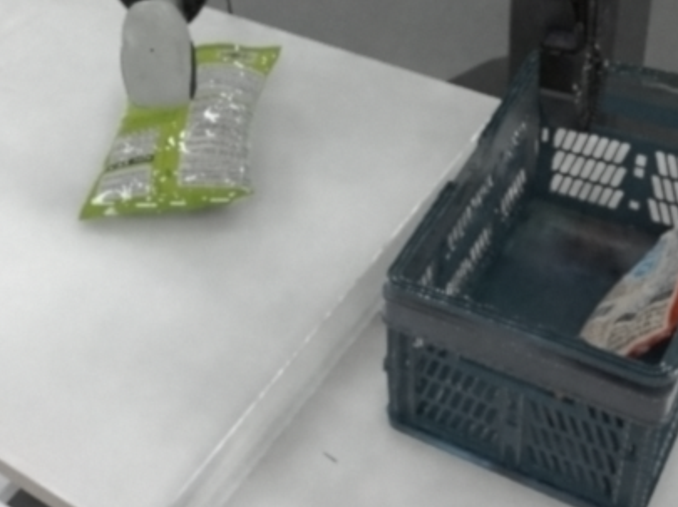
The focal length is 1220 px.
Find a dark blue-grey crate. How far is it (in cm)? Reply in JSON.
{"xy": [623, 454], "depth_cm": 82.3}
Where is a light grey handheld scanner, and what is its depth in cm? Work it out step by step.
Position in the image: (158, 24)
Edges: (120, 33), (187, 25)
Apparent span = √((187 - 120)² + (33 - 25)²) = 67 px
Actual span ≈ 6.1 cm
Depth = focal length × actual span / apparent span = 1220 × 6.1 / 67 = 111.1 cm
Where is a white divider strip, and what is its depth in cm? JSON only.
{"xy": [221, 466], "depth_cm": 91.6}
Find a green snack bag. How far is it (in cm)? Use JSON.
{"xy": [178, 153], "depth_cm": 115.8}
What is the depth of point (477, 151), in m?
0.960
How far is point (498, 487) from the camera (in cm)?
90.3
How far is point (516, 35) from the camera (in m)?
1.693
